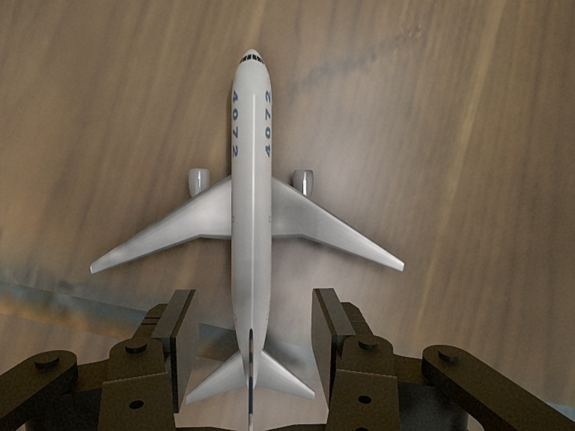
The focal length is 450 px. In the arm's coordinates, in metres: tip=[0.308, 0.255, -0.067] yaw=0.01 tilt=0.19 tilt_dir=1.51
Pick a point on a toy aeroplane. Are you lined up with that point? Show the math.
Toy aeroplane: pixel (284, 212)
Going straight down, the gripper lands at: (255, 302)
Gap right in the image ~ 0.012 m
Gap up in the image ~ 0.036 m
Image right, in the arm's axes = (cos(yaw), sin(yaw)) = (cos(0.01), sin(0.01)) = (1.000, 0.010)
Image up, in the arm's axes = (-sin(yaw), cos(yaw)) = (-0.010, 1.000)
Move = gap right * image right + gap up * image up = 0.012 * (1.000, 0.010) + 0.036 * (-0.010, 1.000) = (0.012, 0.036) m
New position = tip + move = (0.308, 0.255) + (0.012, 0.036) = (0.320, 0.291) m
Length of the move = sqrt(0.012**2 + 0.036**2) = 0.038 m
Lined up (within 0.02 m)? 0.038 >= 0.02, so no
